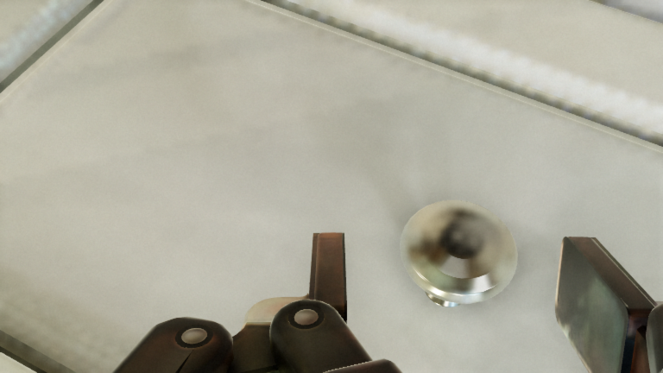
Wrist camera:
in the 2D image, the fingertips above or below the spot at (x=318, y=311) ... above
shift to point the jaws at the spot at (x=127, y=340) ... left 0.083 m / down 0.028 m
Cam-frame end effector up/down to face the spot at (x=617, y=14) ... up
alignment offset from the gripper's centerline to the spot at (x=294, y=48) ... left 0.040 m / up 0.037 m
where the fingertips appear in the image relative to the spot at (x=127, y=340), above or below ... above
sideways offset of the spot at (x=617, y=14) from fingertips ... right 0.085 m
